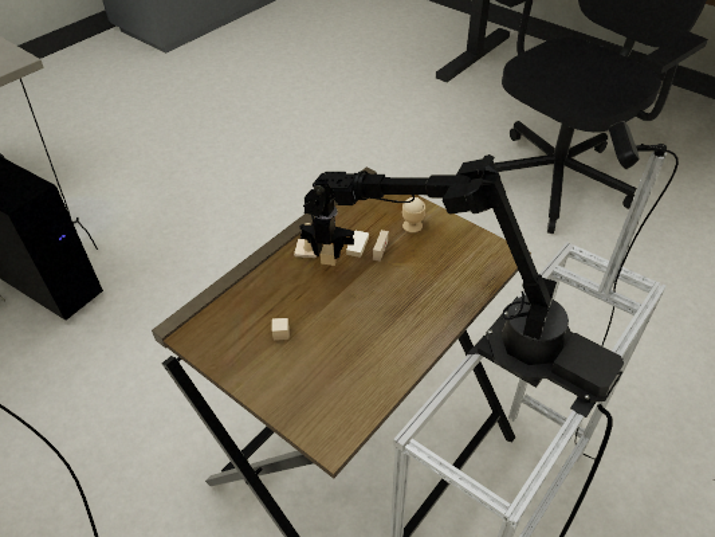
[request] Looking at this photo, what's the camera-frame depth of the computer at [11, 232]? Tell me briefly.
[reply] Roughly 1.88 meters.
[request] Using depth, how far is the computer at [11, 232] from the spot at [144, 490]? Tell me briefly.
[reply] Roughly 0.82 meters.
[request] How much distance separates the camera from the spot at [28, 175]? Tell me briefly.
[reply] Looks like 1.91 meters.
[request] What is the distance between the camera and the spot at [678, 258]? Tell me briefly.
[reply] Somewhere near 2.30 meters.
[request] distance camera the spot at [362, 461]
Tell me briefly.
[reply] Roughly 1.78 meters.
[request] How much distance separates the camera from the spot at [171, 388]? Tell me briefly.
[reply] Approximately 1.96 meters.
